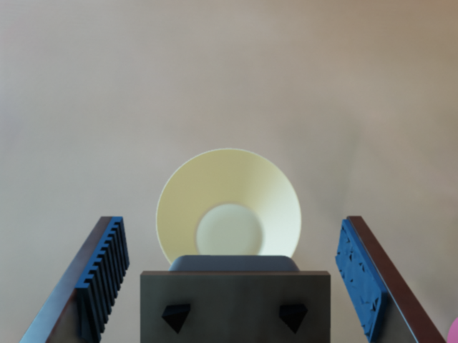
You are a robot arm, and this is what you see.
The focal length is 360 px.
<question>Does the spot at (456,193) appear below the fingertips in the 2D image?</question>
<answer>No.</answer>
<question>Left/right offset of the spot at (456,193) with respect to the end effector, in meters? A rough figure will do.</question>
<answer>Roughly 0.17 m right.</answer>
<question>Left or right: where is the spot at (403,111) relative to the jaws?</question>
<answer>Right.</answer>
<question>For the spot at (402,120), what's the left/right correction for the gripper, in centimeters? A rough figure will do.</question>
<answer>From here, 14 cm right.</answer>
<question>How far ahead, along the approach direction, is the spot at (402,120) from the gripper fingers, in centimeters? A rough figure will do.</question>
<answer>Approx. 16 cm.</answer>
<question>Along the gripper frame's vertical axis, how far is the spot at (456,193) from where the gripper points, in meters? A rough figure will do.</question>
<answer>Go 0.04 m down.</answer>
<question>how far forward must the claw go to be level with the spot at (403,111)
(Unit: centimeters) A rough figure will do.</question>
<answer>Something like 17 cm.</answer>
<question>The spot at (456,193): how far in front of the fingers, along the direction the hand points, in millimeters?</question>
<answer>I'd say 119 mm.</answer>
